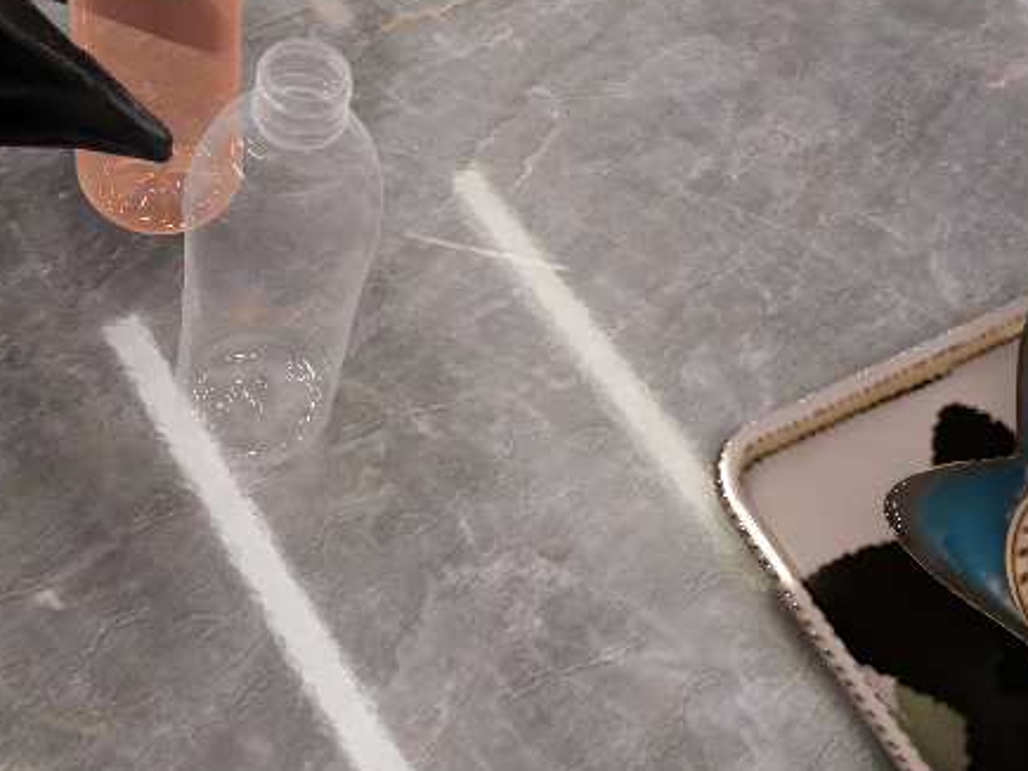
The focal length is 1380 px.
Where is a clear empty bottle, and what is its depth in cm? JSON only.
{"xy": [322, 173], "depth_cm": 37.8}
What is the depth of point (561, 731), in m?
0.455
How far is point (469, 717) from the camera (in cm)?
45.1
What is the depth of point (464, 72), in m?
0.627
